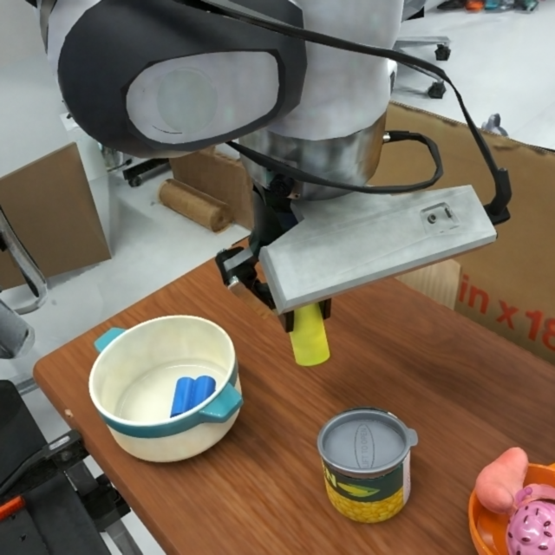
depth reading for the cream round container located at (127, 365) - 60.0 cm.
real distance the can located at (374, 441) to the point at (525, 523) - 11.5 cm.
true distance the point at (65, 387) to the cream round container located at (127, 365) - 7.8 cm.
